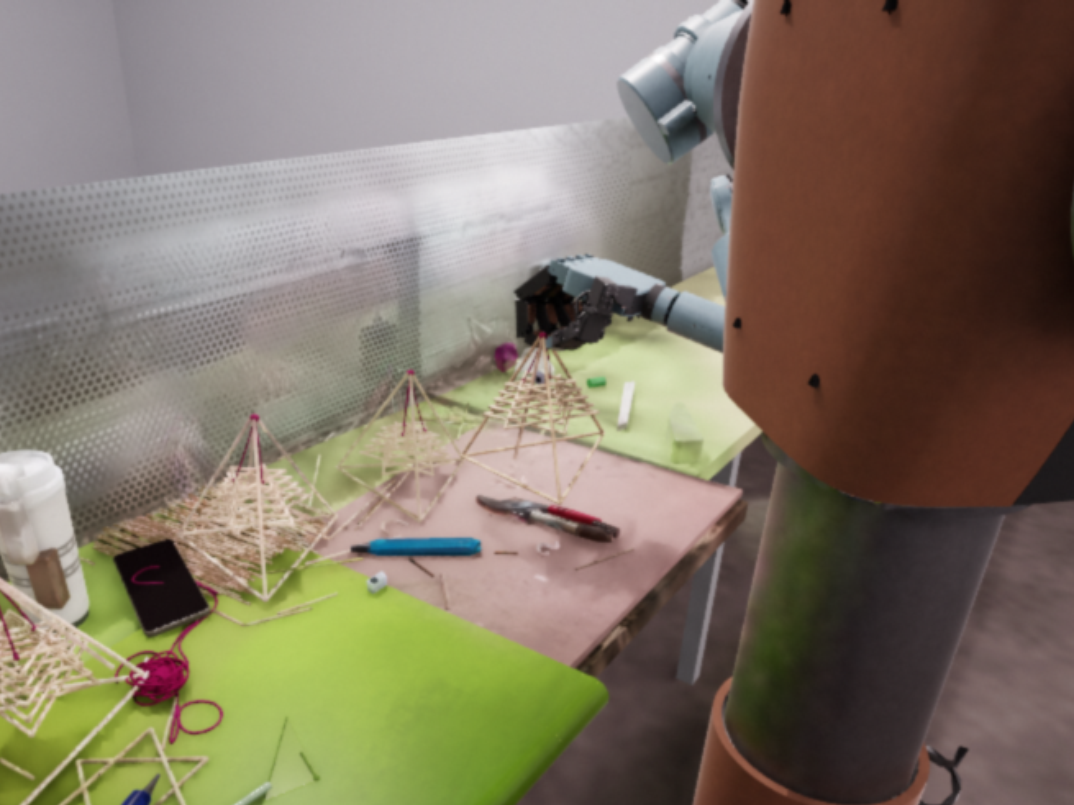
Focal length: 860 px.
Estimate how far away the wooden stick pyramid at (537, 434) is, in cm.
104.6
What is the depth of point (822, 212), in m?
0.44
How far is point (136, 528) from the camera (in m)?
1.11
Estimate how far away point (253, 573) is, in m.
1.01
